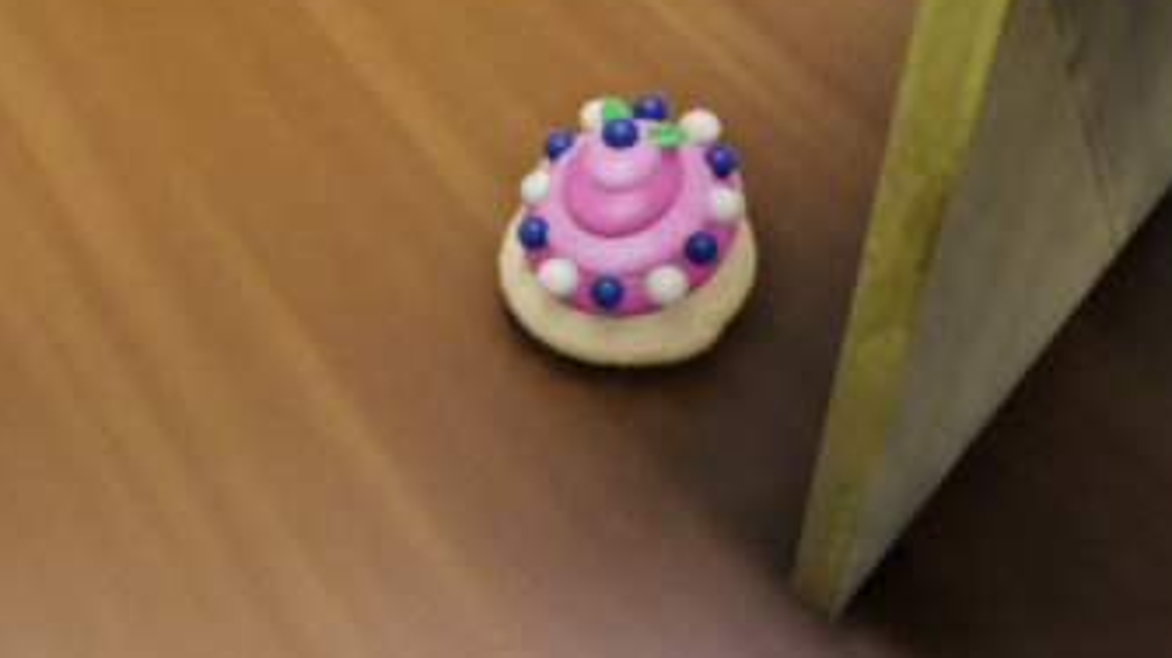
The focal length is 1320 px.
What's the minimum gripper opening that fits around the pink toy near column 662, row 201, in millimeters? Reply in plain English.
About 50 mm across.

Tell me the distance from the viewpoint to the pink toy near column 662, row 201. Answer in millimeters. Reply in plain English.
Roughly 253 mm from the viewpoint.

